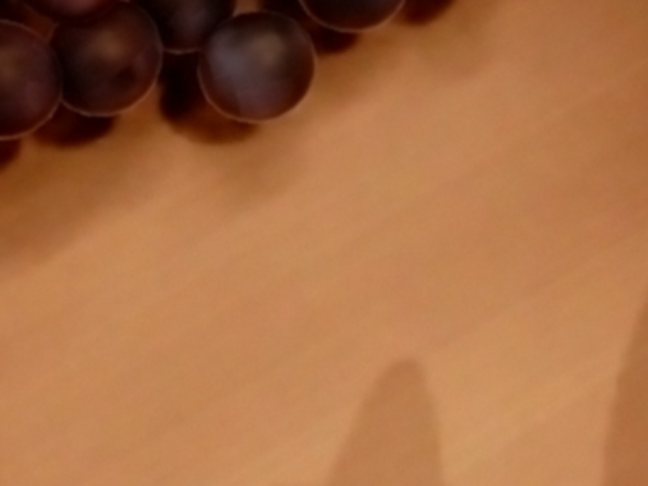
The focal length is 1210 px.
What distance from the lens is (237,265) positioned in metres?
0.19

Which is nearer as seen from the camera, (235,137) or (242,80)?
(242,80)

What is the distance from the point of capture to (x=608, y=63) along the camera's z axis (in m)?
0.20

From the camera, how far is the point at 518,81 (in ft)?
0.65

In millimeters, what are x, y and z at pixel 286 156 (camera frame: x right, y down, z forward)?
(-6, -14, 193)

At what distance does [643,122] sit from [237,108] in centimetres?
6.9

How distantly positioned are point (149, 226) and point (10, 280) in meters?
0.02

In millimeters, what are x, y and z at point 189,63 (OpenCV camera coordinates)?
(-22, -29, 195)

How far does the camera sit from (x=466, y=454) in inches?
7.21

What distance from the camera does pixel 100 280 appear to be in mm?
185

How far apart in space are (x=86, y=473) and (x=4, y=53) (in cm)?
6.3

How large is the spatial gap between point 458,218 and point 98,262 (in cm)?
5.7

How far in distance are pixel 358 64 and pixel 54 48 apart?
0.176 ft

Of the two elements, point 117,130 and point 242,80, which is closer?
point 242,80

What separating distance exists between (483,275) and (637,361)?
0.088 feet

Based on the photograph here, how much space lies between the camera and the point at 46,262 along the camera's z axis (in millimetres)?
185

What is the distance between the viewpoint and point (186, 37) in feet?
0.57

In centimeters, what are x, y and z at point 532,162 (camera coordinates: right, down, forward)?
(3.3, -1.3, 19.6)

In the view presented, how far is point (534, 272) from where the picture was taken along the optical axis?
0.19 m

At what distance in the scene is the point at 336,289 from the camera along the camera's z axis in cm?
18.8
